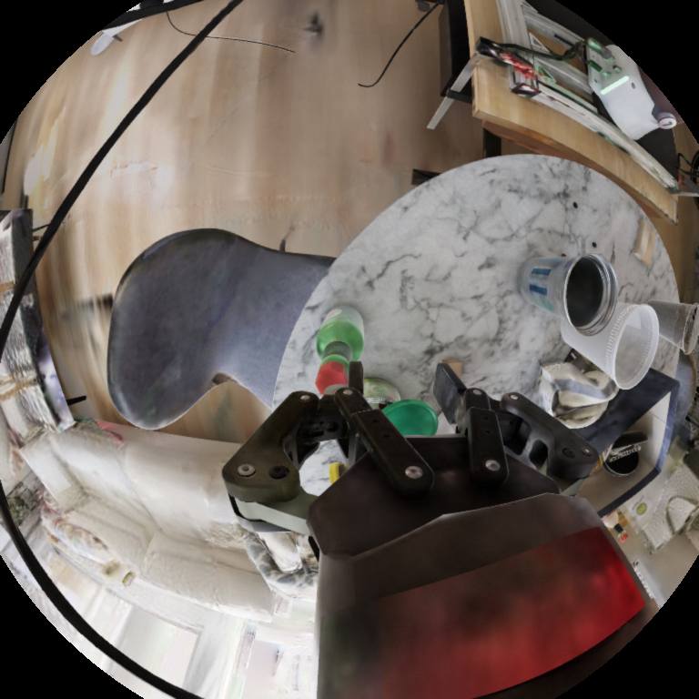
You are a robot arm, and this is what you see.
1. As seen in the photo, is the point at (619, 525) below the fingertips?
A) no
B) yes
B
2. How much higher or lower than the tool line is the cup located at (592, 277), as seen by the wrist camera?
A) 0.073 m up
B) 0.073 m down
A
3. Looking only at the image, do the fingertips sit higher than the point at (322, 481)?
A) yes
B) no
A
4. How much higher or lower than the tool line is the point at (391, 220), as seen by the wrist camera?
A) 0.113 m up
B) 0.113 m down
A
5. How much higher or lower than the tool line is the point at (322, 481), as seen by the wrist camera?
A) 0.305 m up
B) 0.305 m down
B
